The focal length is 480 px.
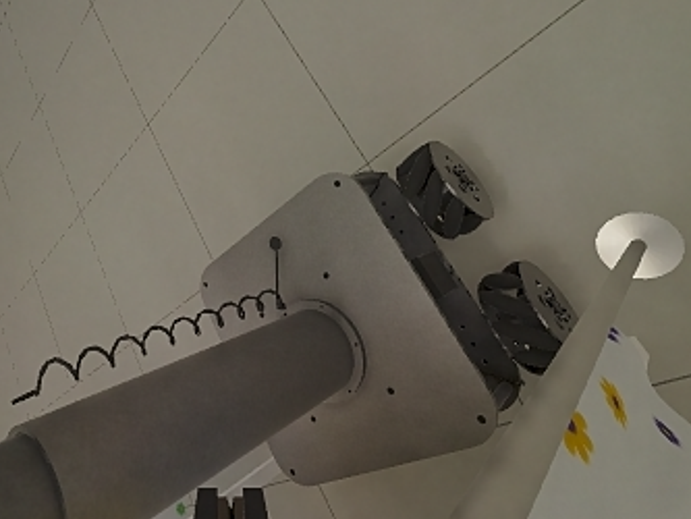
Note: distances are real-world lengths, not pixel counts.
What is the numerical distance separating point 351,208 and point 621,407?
0.46m

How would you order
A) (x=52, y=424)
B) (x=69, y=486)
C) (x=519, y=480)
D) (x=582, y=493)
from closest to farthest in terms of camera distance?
(x=519, y=480) < (x=582, y=493) < (x=69, y=486) < (x=52, y=424)

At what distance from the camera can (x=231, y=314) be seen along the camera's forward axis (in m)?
1.05

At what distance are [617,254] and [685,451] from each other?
16.62 inches

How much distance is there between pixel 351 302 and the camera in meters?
0.89

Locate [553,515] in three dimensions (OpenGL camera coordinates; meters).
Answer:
(0.113, -0.151, -0.354)

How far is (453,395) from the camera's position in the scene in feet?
2.75

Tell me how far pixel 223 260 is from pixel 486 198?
0.54 m

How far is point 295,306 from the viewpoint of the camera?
94.1 centimetres

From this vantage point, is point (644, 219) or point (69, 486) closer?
point (69, 486)

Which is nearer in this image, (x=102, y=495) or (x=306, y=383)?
(x=102, y=495)

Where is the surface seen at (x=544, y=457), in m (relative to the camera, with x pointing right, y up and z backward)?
(0.084, -0.090, -0.270)

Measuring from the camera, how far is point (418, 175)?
91.1 cm

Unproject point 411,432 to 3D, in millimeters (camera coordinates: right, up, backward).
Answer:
(85, -279, -883)

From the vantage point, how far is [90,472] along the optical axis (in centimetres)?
45.6

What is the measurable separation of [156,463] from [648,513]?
434 mm

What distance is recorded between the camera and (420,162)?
91.3 centimetres

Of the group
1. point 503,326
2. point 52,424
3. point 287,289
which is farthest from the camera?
point 287,289

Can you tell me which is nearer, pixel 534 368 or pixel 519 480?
pixel 519 480

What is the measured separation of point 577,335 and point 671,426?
0.923ft

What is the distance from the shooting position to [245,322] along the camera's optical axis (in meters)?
1.03

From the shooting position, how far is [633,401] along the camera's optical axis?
58.7 cm

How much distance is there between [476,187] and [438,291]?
24.1 cm
